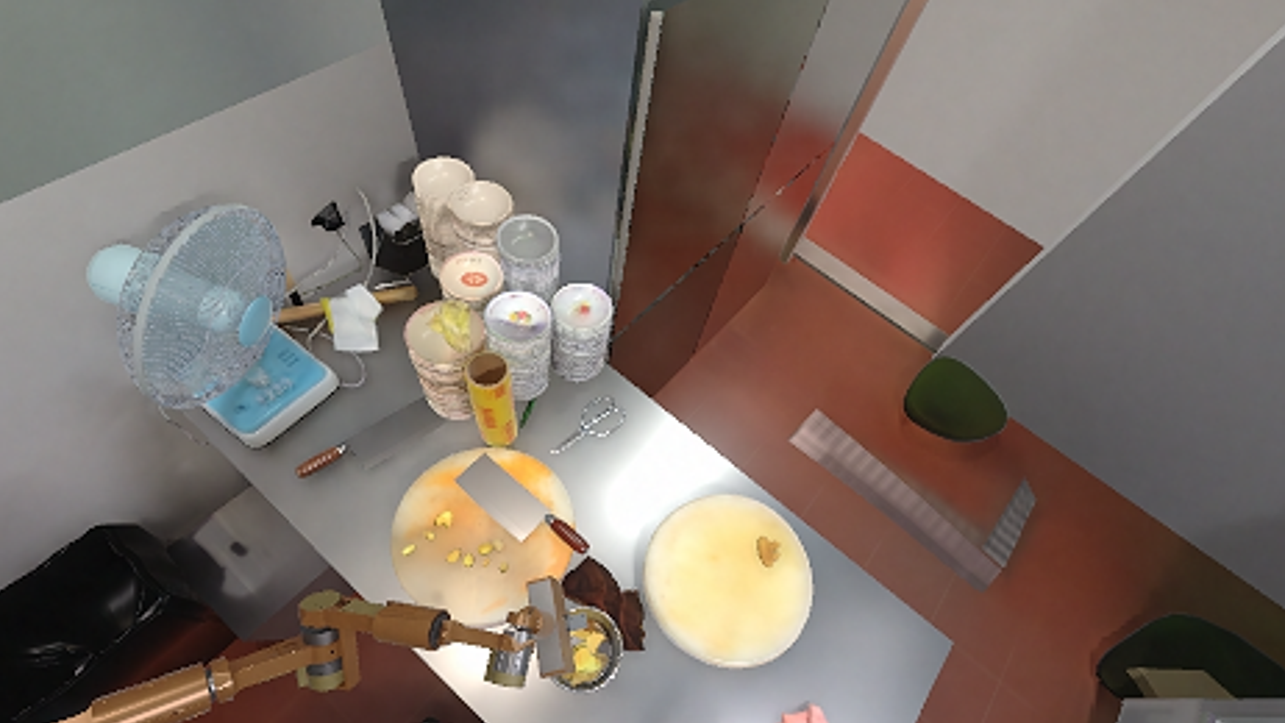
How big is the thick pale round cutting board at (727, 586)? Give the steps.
Real span ≈ 36.5 cm
Edge pixels: (727, 495), (727, 667)
Apparent span = 667 − 495 = 172 px
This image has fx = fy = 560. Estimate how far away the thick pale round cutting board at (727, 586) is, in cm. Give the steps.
Distance = focal length × real span / apparent span = 560 × 36.5 / 172 = 118.8 cm
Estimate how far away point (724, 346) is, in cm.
261.4
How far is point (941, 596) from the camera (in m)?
2.212
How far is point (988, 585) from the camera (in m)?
2.261
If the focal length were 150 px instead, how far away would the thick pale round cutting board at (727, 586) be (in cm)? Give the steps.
Distance = focal length × real span / apparent span = 150 × 36.5 / 172 = 31.8 cm
